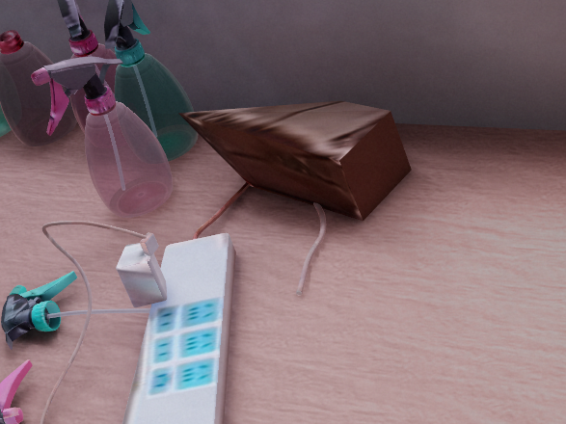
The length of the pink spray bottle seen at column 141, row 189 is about 0.12 metres.
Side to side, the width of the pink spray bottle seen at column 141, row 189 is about 0.08 metres.
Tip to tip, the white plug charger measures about 0.06 metres.
